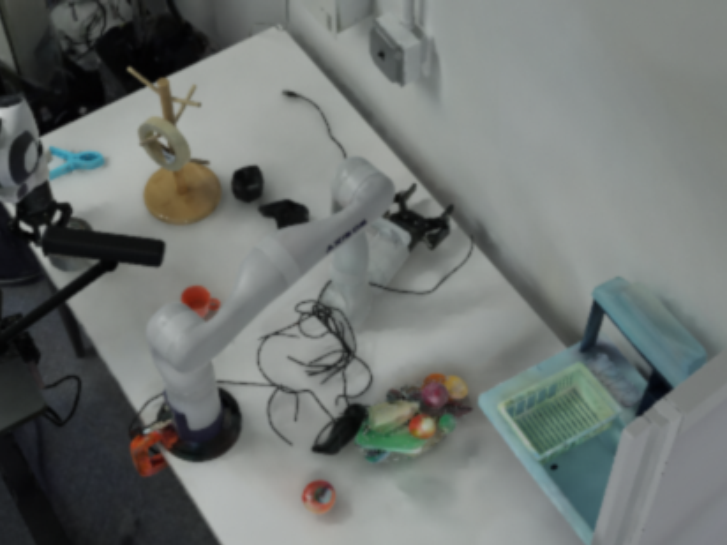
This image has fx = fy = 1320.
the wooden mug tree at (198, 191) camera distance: 277 cm
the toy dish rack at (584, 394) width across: 13 cm
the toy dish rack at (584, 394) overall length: 18 cm
